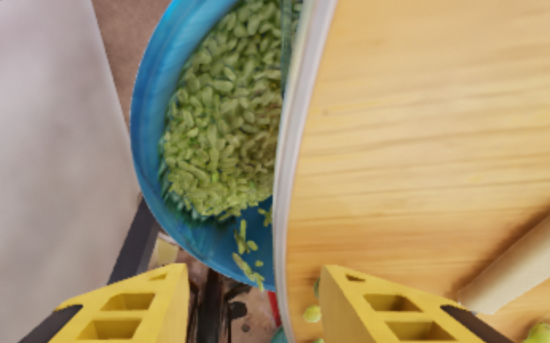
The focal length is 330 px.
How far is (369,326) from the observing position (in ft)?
0.22

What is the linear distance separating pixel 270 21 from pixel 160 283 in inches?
11.64

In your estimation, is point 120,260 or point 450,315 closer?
point 450,315

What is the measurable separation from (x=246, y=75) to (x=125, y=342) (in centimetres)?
30.6

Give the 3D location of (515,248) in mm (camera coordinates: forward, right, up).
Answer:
(167, 110, -36)

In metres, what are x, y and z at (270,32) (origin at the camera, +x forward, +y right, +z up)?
(0.324, -0.007, 0.138)

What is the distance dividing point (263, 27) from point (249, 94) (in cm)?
6.5

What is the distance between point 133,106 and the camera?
0.840ft

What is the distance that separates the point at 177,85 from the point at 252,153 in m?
0.11

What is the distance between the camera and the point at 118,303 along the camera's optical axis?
0.08 meters

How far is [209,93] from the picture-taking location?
0.33 meters

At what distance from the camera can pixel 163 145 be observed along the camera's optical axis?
0.32 meters

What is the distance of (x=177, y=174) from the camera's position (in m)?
0.34

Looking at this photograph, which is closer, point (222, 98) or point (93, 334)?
point (93, 334)

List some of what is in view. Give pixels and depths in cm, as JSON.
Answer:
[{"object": "beige handled knife", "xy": [522, 275], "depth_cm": 16.8}]

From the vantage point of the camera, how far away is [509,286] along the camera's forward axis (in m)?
0.17

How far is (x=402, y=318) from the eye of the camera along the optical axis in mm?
73
